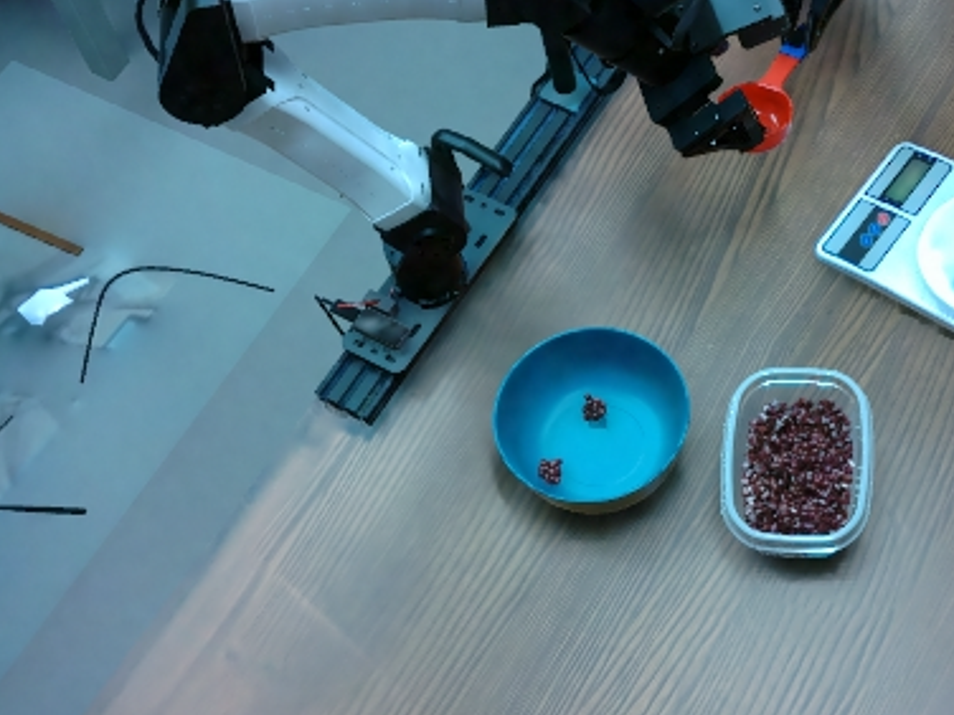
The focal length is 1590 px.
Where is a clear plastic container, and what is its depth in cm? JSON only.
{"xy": [843, 394], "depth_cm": 133.8}
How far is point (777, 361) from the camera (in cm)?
143.0
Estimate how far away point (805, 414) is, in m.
1.349
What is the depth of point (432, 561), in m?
1.366
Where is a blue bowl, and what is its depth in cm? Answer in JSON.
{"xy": [645, 399], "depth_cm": 141.6}
